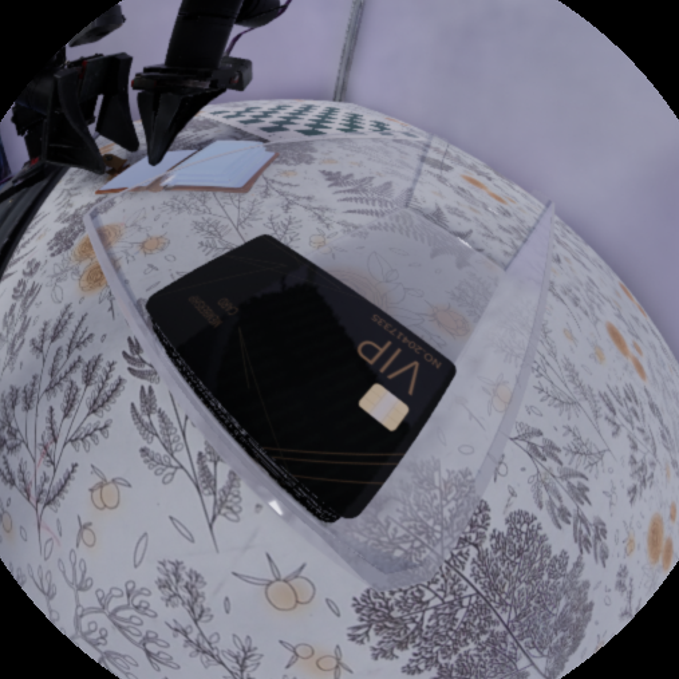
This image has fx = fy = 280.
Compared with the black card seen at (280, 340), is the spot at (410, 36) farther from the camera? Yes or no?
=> yes
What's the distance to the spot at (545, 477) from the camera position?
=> 90 millimeters
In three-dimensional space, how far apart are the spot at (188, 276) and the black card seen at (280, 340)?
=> 42 millimeters
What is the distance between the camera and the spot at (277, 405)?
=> 63 millimeters
